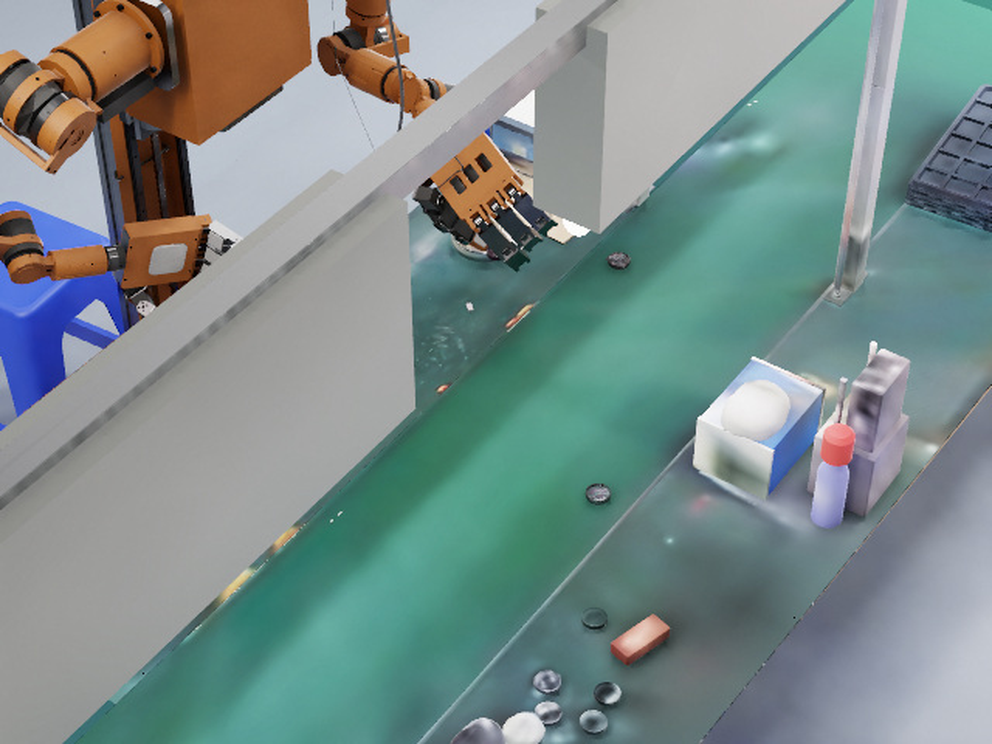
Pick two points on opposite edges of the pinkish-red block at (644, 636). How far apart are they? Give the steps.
Actual span: about 8.7 cm
Edge pixels: (615, 656), (664, 623)
Apparent span = sqrt((664 - 615)^2 + (656 - 623)^2) = 59 px
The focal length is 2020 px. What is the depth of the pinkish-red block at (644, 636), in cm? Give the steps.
Depth = focal length * actual span / apparent span = 2020 * 8.7 / 59 = 297.9 cm
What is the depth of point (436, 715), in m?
2.795
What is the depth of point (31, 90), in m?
2.977
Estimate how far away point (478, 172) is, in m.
3.340
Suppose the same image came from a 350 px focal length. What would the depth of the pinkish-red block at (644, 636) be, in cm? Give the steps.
Depth = focal length * actual span / apparent span = 350 * 8.7 / 59 = 51.6 cm
